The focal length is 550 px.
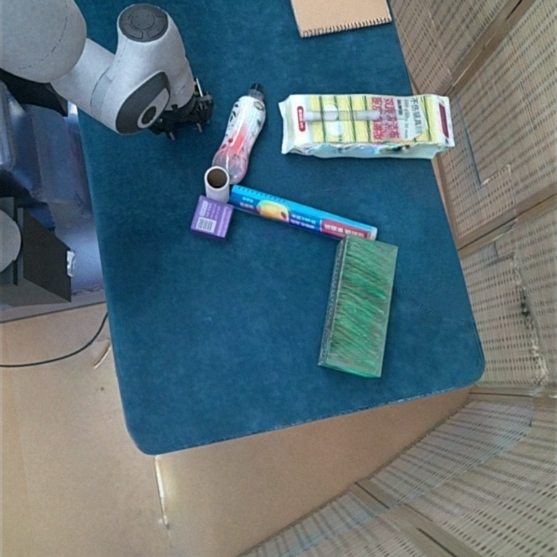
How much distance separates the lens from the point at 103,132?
111.6 centimetres

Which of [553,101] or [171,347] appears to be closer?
[171,347]

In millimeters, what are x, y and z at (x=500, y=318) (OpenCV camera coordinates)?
(653, 118, 1614)

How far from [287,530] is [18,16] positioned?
1.545m

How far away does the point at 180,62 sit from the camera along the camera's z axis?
832 millimetres

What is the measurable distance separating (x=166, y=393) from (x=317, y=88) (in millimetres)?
703

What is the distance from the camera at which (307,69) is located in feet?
3.883

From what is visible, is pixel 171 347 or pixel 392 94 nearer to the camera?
pixel 171 347

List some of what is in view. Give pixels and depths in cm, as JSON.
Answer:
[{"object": "drink bottle", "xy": [246, 115], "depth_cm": 108.0}, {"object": "purple box", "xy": [213, 223], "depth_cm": 105.7}, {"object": "clear tube", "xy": [371, 114], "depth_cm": 107.9}, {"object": "white holder", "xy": [223, 195], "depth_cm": 104.9}]

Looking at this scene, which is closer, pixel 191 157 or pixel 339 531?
pixel 191 157

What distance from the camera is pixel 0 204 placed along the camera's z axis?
41.37 inches

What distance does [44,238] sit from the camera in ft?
3.927

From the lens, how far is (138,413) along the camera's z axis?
1.022 m

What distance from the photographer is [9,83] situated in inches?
50.67

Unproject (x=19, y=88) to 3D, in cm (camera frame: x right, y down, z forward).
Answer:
(-61.8, -45.2, 131.2)

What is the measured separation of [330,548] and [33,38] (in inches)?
49.57

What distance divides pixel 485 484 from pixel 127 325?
2.753 feet

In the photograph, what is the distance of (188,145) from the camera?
3.699 ft
